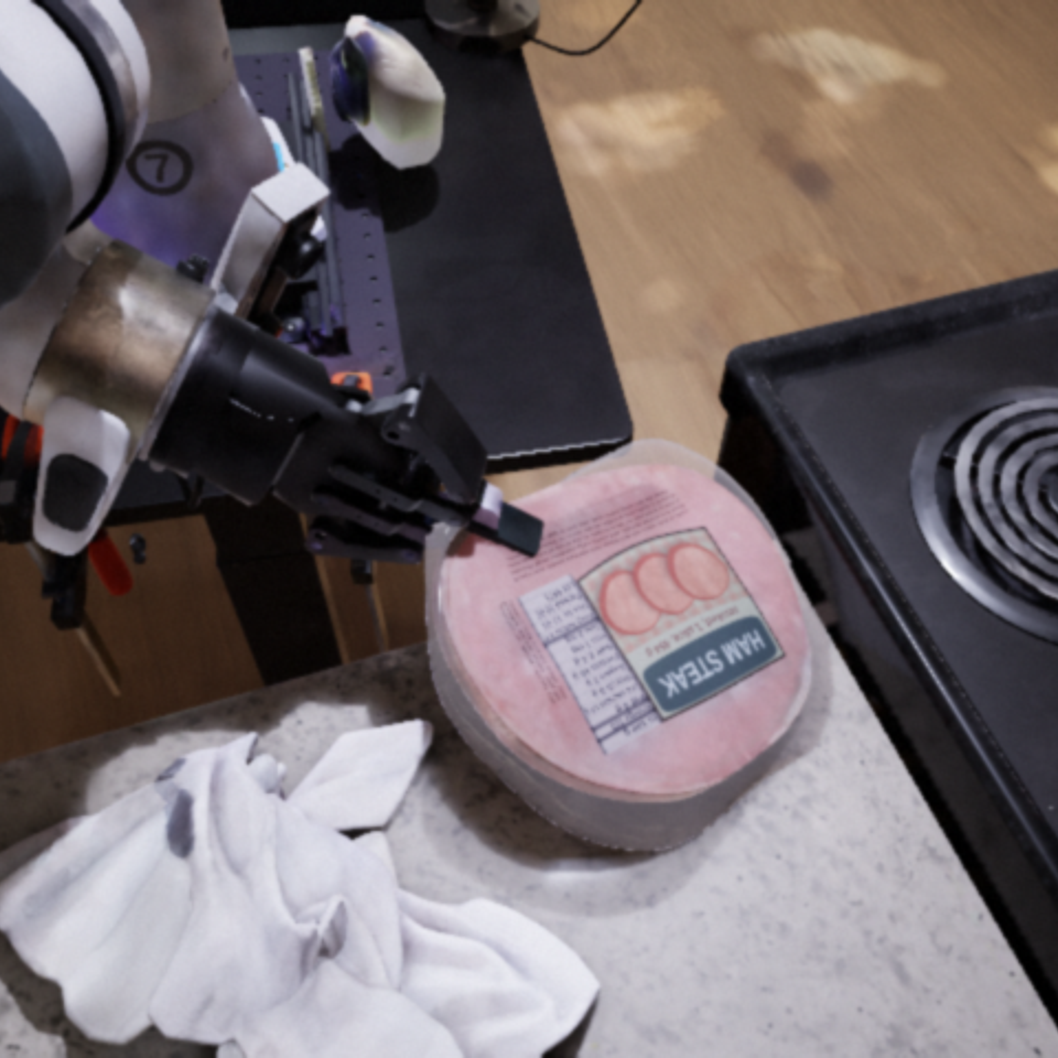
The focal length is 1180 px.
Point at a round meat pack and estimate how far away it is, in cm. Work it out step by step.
Location: (571, 679)
Edge pixels: (557, 485), (700, 832)
Size in the image = √((700 − 557)² + (832 − 485)²) = 375 px
Real size ≈ 18.4 cm
Depth = focal length × real size ÷ size in the image = 1180 × 18.4 ÷ 375 = 57.9 cm
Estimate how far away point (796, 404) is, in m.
0.689
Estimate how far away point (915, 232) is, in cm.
221.9
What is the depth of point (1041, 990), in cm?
54.2
